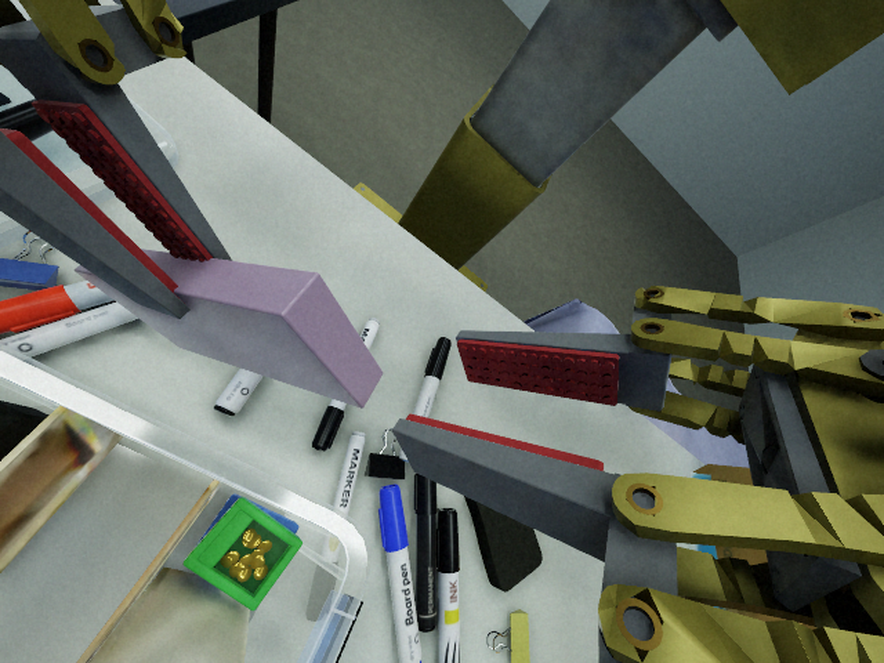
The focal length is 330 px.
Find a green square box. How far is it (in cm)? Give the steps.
Position in the image: (239, 560)
Edge pixels: (211, 529), (278, 578)
Span in pixels = √((278 - 211)² + (578 - 529)²) = 83 px
Physical span ≈ 5.4 cm
Depth = focal length × physical span / span in pixels = 330 × 5.4 / 83 = 21.5 cm
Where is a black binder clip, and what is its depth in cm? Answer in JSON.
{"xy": [387, 468], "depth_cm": 29.7}
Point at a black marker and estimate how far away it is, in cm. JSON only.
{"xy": [427, 571], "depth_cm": 27.9}
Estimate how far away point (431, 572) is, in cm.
28.0
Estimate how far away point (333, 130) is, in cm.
134.9
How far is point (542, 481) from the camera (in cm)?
7.4
